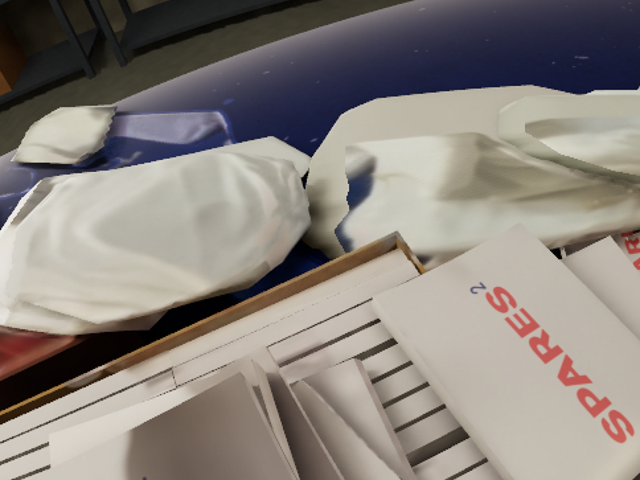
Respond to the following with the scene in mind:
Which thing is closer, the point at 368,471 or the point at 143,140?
the point at 368,471

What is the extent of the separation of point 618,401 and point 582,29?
78.3cm

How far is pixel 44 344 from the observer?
55.1cm

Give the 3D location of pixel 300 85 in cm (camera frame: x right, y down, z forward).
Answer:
(-3.2, -25.6, 86.5)

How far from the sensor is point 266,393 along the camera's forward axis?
27.9 centimetres

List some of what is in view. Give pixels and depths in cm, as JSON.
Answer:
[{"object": "closed white box", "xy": [537, 419], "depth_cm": 28.6}, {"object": "bag", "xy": [83, 250], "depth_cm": 53.7}]

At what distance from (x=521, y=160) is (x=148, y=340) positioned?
1.512 feet

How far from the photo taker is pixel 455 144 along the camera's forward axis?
1.903ft

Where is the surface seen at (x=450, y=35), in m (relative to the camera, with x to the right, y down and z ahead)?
(0.229, -0.364, 0.886)

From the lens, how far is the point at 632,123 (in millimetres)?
492

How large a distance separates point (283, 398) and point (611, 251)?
0.285 metres

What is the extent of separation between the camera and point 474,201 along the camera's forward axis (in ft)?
1.756

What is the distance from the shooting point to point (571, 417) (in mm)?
283

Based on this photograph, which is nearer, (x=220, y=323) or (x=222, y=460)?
(x=222, y=460)

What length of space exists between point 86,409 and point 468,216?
401 millimetres

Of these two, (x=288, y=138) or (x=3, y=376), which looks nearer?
(x=3, y=376)

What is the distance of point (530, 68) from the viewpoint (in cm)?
78.3

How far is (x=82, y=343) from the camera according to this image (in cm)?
54.3
